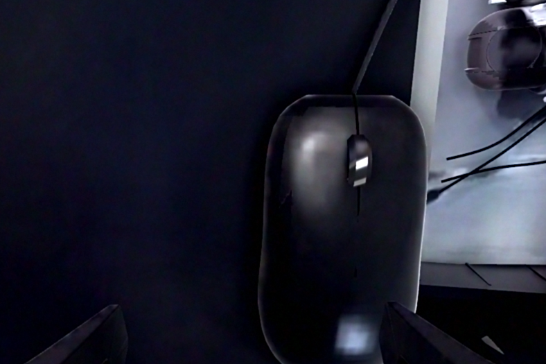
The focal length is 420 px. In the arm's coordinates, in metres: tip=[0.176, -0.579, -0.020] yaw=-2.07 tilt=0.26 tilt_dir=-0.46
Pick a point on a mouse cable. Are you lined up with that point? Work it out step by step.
Mouse cable: pixel (371, 46)
Where the gripper would land: (252, 251)
Offset right in the image ~ 0.041 m
Offset up in the image ~ 0.075 m
Image right, in the arm's axes = (cos(yaw), sin(yaw)) = (cos(-2.07), sin(-2.07)) = (-0.479, -0.878)
Image up, in the arm's axes = (-sin(yaw), cos(yaw)) = (0.878, -0.479)
Move = offset right * image right + offset up * image up = 0.041 * (-0.479, -0.878) + 0.075 * (0.878, -0.479) = (0.046, -0.072) m
Target = tip + move = (0.176, -0.579) + (0.046, -0.072) = (0.222, -0.651) m
Length of the move = sqrt(0.046**2 + (-0.072)**2) = 0.085 m
Lined up (within 0.02 m)? 0.085 >= 0.02, so no
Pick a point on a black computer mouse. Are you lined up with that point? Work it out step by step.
Black computer mouse: pixel (333, 297)
Where the gripper would land: (252, 251)
Offset right in the image ~ 0.026 m
Offset up in the image ~ -0.004 m
Image right, in the arm's axes = (cos(yaw), sin(yaw)) = (cos(-2.07), sin(-2.07)) = (-0.479, -0.878)
Image up, in the arm's axes = (-sin(yaw), cos(yaw)) = (0.878, -0.479)
Move = offset right * image right + offset up * image up = 0.026 * (-0.479, -0.878) + (-0.004) * (0.878, -0.479) = (-0.016, -0.021) m
Target = tip + move = (0.176, -0.579) + (-0.016, -0.021) = (0.160, -0.600) m
Length of the move = sqrt((-0.016)**2 + (-0.021)**2) = 0.026 m
Lined up (within 0.02 m)? 0.026 >= 0.02, so no
